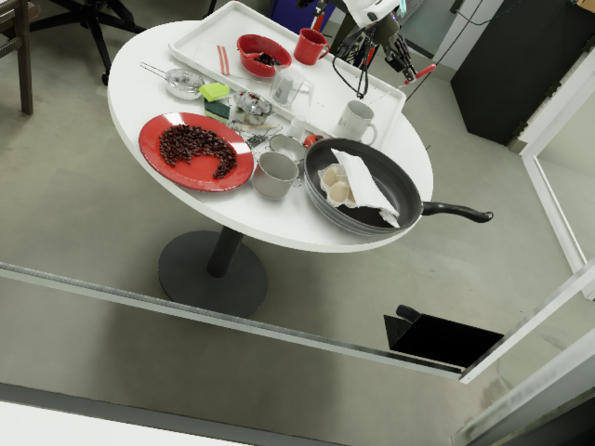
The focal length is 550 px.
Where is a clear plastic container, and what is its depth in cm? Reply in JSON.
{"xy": [289, 91], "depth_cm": 147.3}
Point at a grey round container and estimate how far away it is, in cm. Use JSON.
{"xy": [267, 181], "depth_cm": 120.5}
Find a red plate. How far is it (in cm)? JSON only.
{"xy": [202, 170], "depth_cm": 122.2}
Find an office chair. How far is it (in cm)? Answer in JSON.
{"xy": [80, 12], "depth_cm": 250.7}
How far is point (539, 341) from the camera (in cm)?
239.5
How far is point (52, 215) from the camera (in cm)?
189.3
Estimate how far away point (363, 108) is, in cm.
150.5
